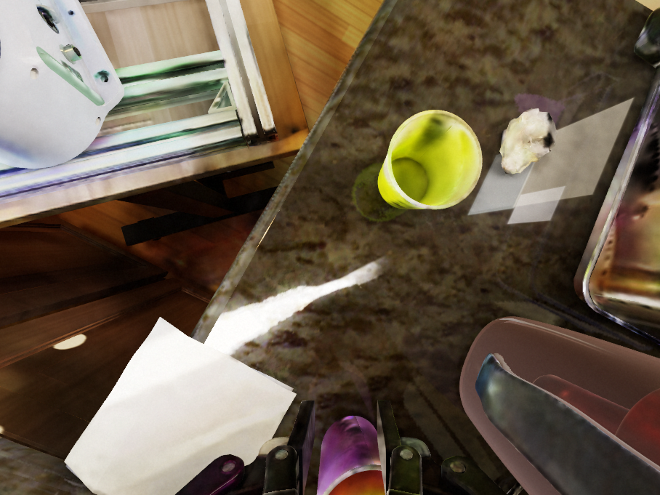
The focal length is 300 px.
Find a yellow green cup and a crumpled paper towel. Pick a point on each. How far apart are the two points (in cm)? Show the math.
Yellow green cup: pixel (421, 153), depth ~ 30.8 cm
Crumpled paper towel: pixel (520, 145), depth ~ 31.3 cm
Gap across the image ~ 10.6 cm
Depth gap = 31.3 - 30.8 = 0.5 cm
Total distance = sqrt(gap across the image**2 + depth gap**2) = sqrt(10.6**2 + 0.5**2) = 10.6 cm
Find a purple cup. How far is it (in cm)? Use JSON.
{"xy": [339, 459], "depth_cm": 24.0}
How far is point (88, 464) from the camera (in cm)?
26.9
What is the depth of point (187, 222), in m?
1.035
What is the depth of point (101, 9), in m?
0.382
